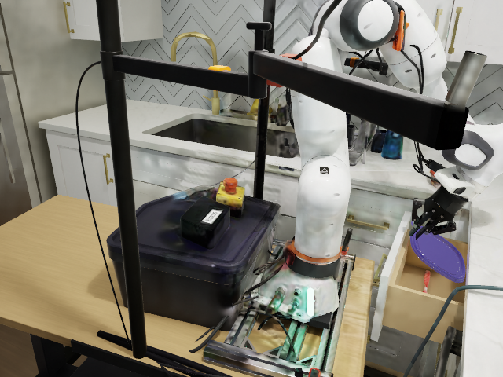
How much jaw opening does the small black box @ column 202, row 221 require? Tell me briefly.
Looks like 109 mm.
